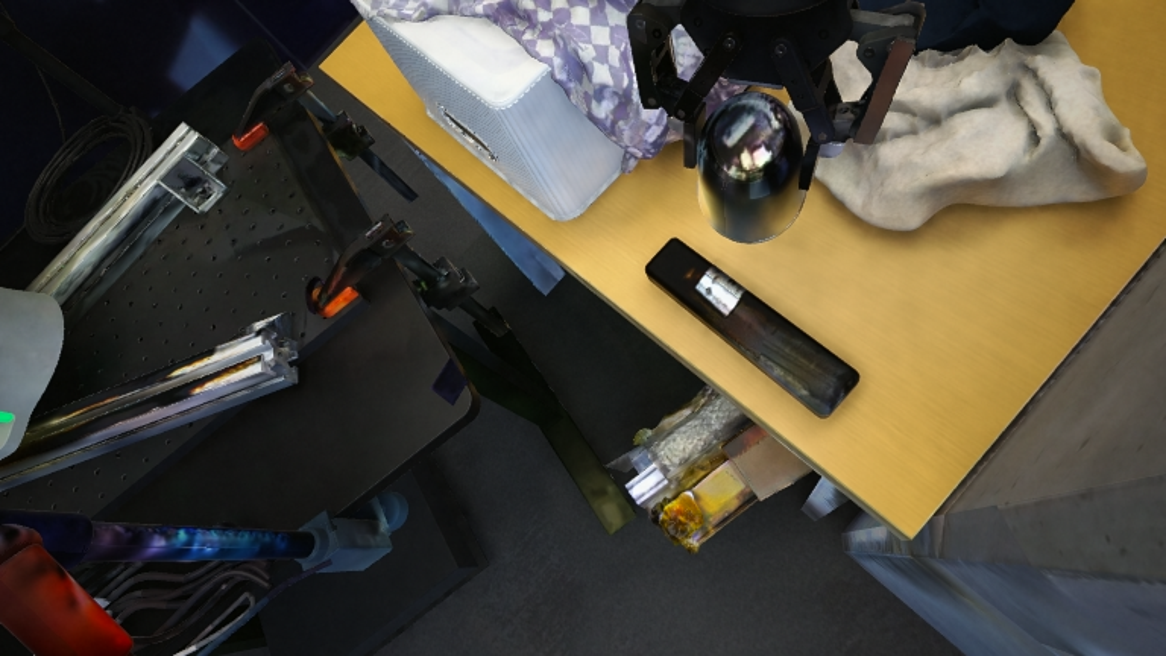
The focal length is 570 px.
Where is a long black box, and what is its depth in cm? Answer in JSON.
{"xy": [702, 287], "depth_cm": 48.7}
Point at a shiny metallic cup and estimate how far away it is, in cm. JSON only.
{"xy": [741, 155], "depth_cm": 32.8}
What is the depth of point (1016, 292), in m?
0.436
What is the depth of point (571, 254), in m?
0.572
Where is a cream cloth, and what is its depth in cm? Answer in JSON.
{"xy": [990, 140], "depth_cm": 42.4}
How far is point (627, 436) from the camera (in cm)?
124.1
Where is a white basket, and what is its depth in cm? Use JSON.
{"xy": [477, 88], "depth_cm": 46.4}
